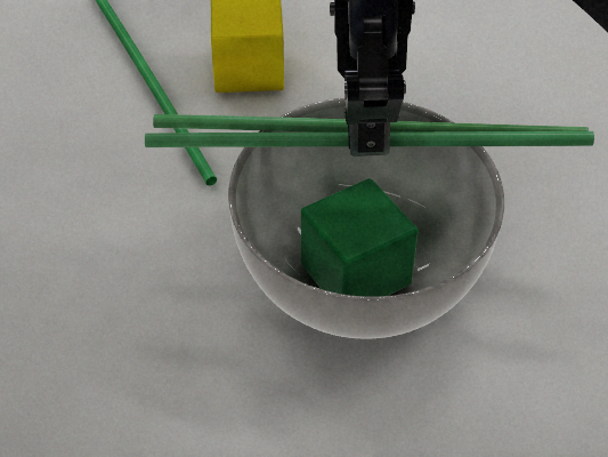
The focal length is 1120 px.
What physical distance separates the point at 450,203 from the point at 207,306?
0.159 metres

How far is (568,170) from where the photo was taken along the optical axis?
0.744 metres

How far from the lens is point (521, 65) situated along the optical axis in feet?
2.677

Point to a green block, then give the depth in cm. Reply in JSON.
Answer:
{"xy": [340, 256], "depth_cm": 61.5}

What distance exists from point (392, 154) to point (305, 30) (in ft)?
0.638

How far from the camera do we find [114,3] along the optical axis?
0.864 metres

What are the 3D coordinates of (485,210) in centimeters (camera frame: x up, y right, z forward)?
(1.0, 10.4, 63.9)

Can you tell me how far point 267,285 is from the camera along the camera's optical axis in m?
0.598

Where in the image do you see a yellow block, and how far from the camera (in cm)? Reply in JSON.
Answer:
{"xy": [259, 51], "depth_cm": 76.8}

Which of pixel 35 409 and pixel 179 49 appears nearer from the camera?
pixel 35 409

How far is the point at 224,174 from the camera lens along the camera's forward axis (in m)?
0.741

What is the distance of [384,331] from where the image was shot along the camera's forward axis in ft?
1.966

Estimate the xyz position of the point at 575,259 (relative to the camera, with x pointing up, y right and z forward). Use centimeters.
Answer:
(-1.9, 16.8, 69.2)

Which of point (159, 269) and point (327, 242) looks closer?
point (327, 242)

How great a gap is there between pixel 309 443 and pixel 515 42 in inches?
14.78

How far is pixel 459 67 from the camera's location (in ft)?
2.671

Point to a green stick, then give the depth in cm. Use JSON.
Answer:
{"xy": [304, 137], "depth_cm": 60.9}

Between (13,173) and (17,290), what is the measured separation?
10.2cm

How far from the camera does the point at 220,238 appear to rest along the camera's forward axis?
0.703 m

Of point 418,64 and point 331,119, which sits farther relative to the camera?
point 418,64
